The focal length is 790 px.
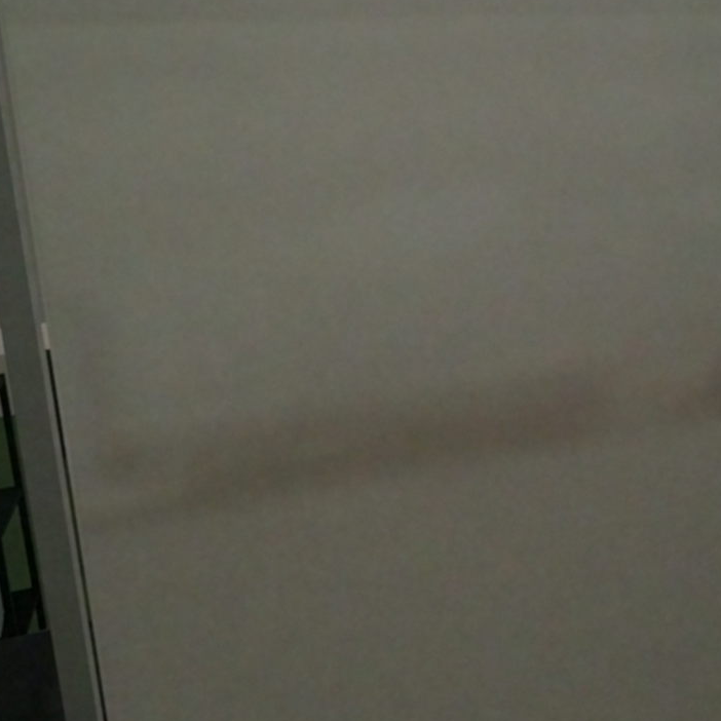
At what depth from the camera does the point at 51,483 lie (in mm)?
794

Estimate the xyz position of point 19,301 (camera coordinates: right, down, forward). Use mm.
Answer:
(-313, -56, 749)

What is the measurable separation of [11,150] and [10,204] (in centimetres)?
5.2

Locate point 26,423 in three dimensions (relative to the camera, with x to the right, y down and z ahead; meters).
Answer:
(-0.314, 0.058, 0.776)

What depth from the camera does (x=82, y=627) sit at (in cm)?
83.4

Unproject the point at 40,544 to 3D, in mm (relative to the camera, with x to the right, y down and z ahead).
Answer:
(-309, 177, 806)

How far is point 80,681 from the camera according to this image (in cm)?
84.7

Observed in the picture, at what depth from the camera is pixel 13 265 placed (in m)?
0.741

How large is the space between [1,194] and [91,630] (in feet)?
5.301

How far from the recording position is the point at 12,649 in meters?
2.028

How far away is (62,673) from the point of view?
84.0 cm

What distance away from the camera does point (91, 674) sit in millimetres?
854

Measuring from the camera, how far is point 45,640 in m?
2.052

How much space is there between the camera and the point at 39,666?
1950 millimetres
